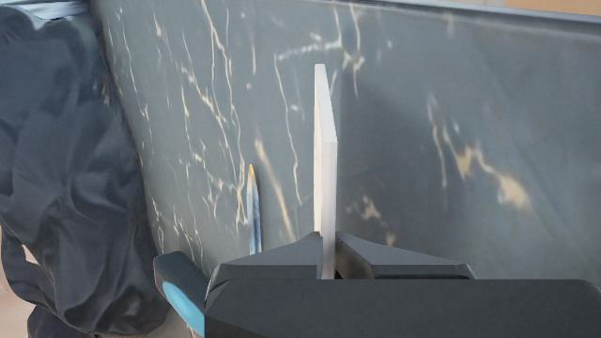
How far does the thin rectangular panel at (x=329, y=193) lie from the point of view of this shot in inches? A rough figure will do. 6
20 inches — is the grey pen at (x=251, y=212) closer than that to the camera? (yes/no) Yes
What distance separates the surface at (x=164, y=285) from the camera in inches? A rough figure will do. 17
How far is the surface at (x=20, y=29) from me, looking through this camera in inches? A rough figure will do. 19
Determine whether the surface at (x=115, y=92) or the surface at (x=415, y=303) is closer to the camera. surface at (x=415, y=303)
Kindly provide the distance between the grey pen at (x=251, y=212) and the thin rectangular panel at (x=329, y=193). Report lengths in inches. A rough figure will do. 7
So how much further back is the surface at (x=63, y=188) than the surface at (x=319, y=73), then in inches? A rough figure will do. 11
